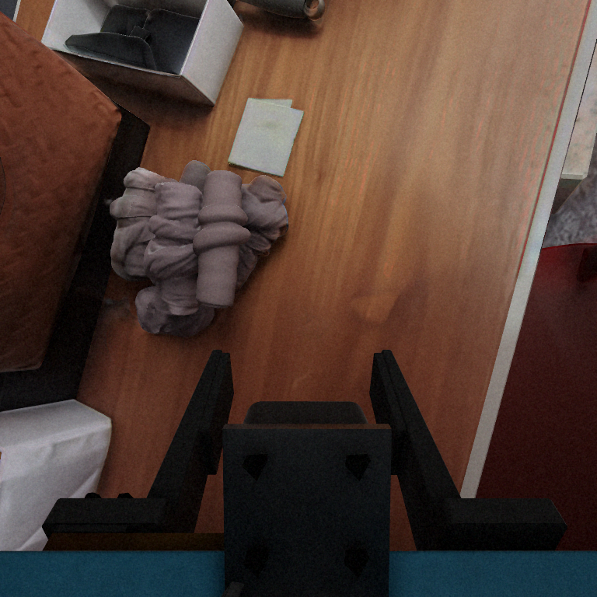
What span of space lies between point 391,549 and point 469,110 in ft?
1.178

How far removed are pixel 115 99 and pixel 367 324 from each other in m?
0.418

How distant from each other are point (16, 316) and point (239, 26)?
35.3 centimetres

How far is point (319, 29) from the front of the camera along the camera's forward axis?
0.369m

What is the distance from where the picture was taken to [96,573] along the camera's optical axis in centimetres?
7.3

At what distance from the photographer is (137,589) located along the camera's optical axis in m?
0.070

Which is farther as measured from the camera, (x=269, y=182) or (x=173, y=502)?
(x=269, y=182)

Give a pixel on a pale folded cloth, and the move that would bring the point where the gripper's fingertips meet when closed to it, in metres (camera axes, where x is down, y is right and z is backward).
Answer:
(267, 142), offset (-0.186, -0.033, -0.216)

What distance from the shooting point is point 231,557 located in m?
0.062

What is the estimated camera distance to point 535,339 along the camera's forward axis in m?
0.442

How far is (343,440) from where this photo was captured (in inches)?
2.40

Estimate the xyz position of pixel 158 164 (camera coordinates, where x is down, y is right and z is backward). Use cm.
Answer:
(-15.3, -16.0, -43.5)

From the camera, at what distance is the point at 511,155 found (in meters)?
0.294

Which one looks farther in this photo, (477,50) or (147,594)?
(477,50)

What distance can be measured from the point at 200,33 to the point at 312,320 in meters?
0.290

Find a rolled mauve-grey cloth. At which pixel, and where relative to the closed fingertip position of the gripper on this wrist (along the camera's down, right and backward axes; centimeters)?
(213, 272), offset (-5.2, -7.0, -14.4)

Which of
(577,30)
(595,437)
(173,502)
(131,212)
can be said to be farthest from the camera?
(595,437)

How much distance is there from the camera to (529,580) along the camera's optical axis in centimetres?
7.2

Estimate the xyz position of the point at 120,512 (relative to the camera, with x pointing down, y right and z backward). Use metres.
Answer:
(0.049, -0.041, -0.088)
